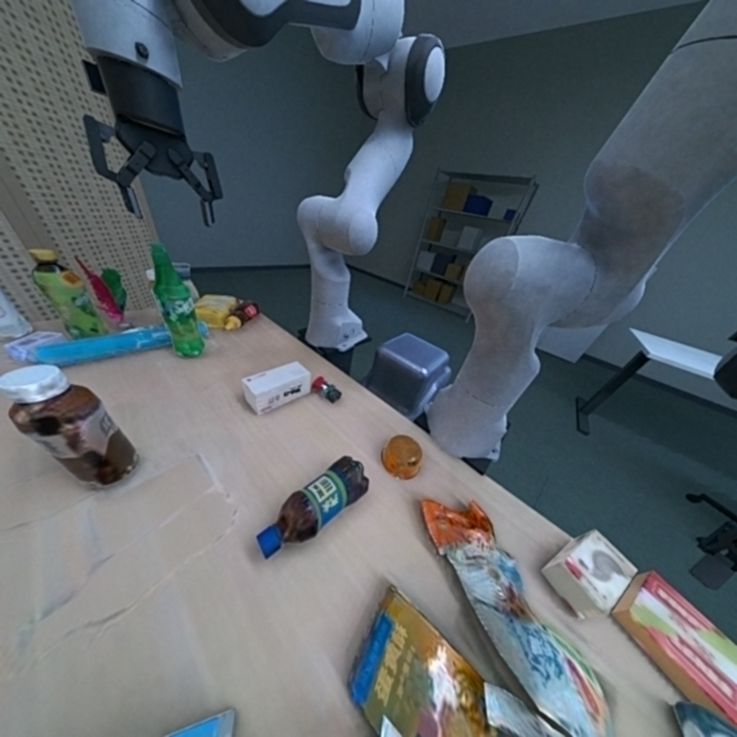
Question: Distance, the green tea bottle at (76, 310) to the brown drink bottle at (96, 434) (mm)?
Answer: Just about 450 mm.

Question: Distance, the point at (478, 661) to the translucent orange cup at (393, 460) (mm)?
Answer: Just about 232 mm.

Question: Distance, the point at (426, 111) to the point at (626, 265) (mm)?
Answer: Just about 536 mm.

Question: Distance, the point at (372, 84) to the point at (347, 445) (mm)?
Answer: Just about 792 mm.

